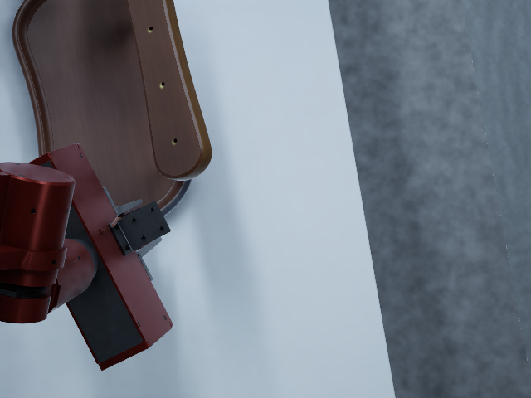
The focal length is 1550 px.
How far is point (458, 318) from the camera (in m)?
2.165
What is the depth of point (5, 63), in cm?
139.3
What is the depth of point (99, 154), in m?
1.367
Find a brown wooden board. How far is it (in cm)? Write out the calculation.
Pixel: (163, 83)
Endpoints: (144, 92), (193, 83)
Size in pixels = √((193 - 144)² + (92 - 83)²) = 50 px
True size ≈ 4.0 cm
Distance from the camera = focal length × true size / size in pixels = 1550 × 4.0 / 50 = 124.0 cm
